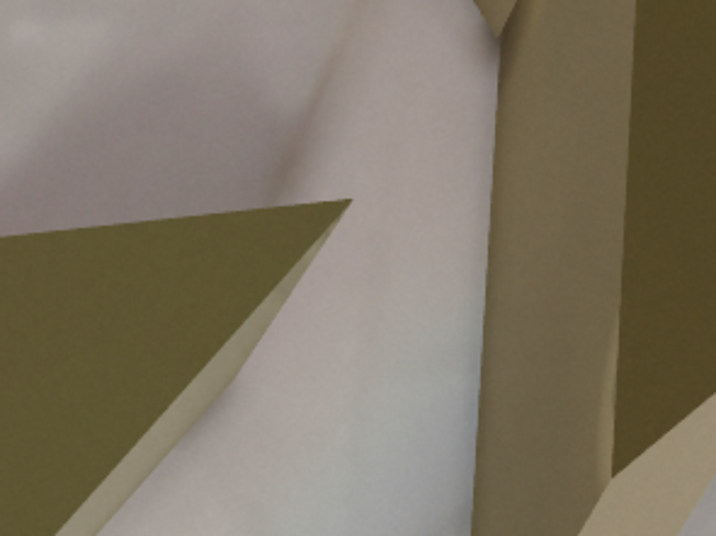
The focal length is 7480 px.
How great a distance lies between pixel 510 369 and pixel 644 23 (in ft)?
0.55

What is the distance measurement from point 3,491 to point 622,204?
211 mm

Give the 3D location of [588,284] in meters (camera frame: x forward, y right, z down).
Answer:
(2.345, 0.072, 0.005)

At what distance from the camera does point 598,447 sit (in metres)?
2.29

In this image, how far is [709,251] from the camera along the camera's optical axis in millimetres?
2307

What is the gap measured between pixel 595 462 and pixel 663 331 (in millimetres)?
45

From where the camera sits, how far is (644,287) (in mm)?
2296

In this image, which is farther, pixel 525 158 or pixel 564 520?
pixel 525 158

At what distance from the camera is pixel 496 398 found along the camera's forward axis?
8.110 ft

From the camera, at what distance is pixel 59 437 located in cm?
228.9

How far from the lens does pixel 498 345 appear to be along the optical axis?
2481 mm

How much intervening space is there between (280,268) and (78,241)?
0.212ft

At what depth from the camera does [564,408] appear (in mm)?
2355

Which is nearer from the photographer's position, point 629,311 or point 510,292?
point 629,311

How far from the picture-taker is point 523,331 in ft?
8.01

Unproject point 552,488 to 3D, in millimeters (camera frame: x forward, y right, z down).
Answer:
(2356, 61, 70)

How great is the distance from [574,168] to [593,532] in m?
0.14

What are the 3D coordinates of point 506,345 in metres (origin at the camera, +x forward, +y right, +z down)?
(2.468, 0.049, 0.026)

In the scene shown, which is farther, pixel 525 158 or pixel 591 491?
pixel 525 158

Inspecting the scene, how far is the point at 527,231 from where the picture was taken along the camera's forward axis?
245.9cm

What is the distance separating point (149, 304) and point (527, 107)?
223 mm
